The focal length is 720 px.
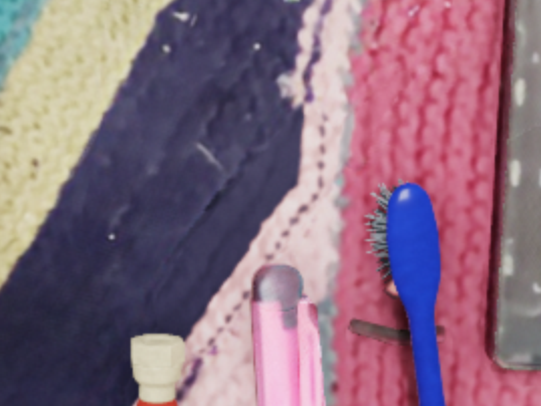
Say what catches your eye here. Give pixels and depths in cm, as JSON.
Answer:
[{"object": "pink utility knife", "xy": [280, 366], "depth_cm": 20.3}]

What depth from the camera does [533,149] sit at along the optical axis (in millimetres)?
214

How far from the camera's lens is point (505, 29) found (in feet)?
0.69

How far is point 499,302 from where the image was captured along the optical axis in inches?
8.47

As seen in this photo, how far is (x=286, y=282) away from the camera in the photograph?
202mm

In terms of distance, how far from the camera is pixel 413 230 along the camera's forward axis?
19.8 centimetres

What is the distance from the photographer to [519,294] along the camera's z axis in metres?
0.22

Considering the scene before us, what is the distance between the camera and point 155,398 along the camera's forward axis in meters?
0.20
